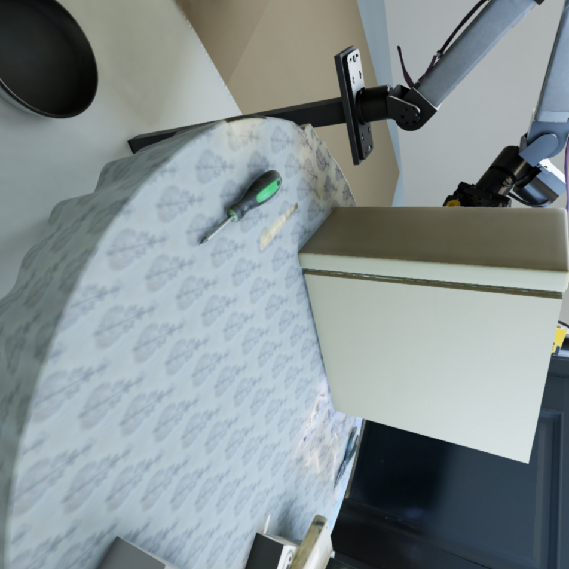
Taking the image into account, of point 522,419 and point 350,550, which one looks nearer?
point 522,419

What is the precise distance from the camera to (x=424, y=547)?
1279mm

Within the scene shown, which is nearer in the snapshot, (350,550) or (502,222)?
(502,222)

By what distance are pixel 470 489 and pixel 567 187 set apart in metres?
1.07

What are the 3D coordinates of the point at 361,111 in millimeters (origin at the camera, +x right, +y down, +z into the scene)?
(151, -339, 791)

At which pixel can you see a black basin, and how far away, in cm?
(60, 67), 96.5 cm

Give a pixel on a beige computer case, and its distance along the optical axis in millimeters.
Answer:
[495,303], 534 millimeters

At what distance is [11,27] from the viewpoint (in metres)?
0.87

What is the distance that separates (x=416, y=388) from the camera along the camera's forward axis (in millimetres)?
697

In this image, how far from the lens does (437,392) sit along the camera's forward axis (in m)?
0.68

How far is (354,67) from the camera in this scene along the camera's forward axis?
77.4cm

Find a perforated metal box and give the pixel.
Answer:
(262, 567)

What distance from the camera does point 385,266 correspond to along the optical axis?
1.909 feet

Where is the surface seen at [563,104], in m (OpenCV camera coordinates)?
(0.445, -0.288, 0.645)

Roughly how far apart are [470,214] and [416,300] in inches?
6.47

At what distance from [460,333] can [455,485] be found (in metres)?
1.02

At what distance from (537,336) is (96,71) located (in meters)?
1.09

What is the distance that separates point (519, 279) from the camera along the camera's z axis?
501 millimetres

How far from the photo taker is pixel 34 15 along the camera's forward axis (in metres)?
0.91

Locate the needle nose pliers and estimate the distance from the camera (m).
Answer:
(342, 470), 0.894 m

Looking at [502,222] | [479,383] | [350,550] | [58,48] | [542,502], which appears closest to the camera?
[502,222]
